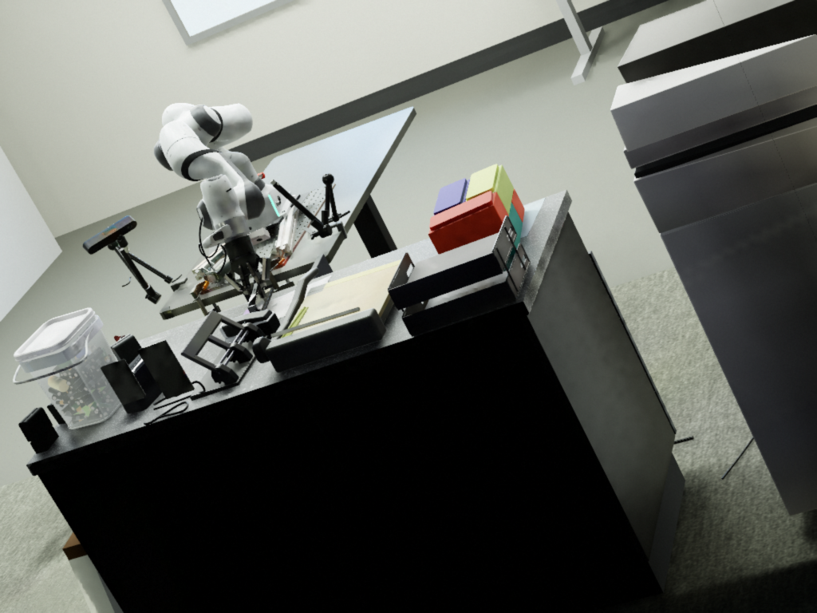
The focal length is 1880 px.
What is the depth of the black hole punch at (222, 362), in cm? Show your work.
Actual size ≈ 16.8 cm
Opposite edges: (189, 340), (244, 377)
Size in the image = √((244 − 189)² + (377 − 340)²) = 66 px
Distance from the camera = focal length × actual size ÷ size in the image = 1880 × 16.8 ÷ 66 = 478.5 cm
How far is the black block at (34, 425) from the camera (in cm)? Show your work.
Actual size ≈ 7.9 cm
Opposite edges: (24, 435), (46, 414)
Size in the image = √((46 − 24)² + (435 − 414)²) = 30 px
Distance from the camera = focal length × actual size ÷ size in the image = 1880 × 7.9 ÷ 30 = 495.1 cm
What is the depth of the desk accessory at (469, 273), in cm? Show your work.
Actual size ≈ 34.2 cm
Opposite edges: (393, 301), (526, 253)
Size in the image = √((526 − 393)² + (301 − 253)²) = 141 px
Distance from the camera = focal length × actual size ÷ size in the image = 1880 × 34.2 ÷ 141 = 456.0 cm
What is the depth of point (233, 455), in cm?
470.7
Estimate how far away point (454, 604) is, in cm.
476.5
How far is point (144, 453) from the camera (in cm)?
477.1
